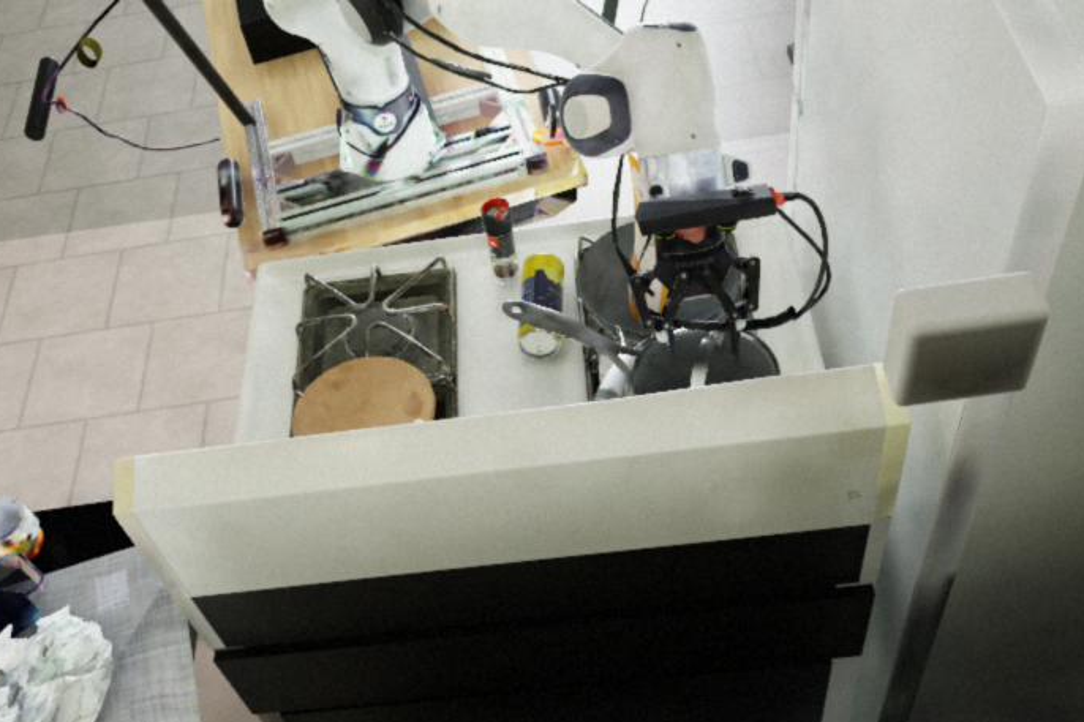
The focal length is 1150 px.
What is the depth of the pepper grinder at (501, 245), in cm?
159.4
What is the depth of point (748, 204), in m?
1.122
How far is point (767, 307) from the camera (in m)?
1.510
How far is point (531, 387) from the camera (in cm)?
147.9
